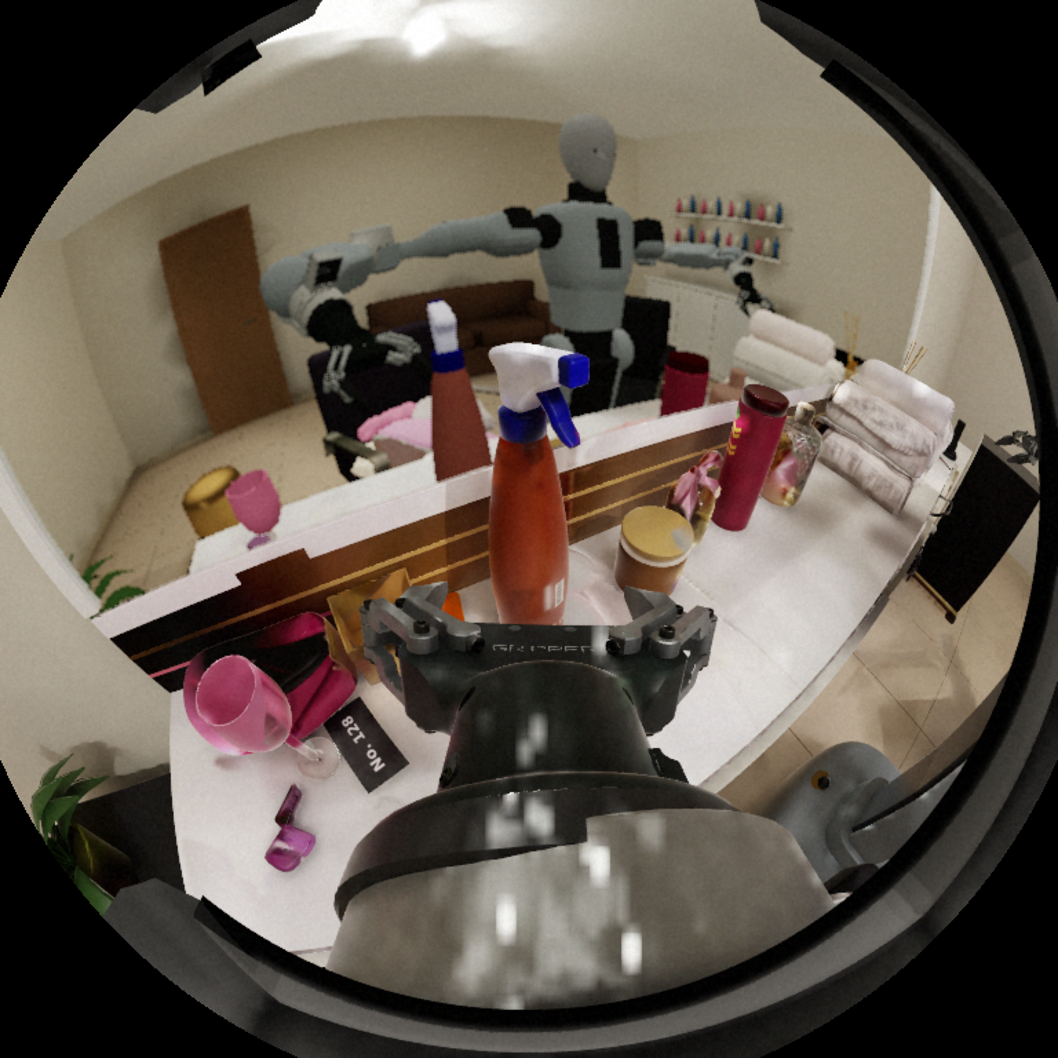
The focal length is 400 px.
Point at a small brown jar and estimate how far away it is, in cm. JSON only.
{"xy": [664, 579], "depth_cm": 38.2}
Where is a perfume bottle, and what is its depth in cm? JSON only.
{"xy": [693, 500], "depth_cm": 41.5}
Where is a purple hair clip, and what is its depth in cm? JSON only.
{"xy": [292, 847], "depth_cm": 20.8}
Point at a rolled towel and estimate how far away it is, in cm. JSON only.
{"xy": [857, 419], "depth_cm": 54.3}
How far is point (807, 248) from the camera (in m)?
0.356
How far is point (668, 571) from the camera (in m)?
0.375
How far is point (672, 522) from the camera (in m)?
0.393
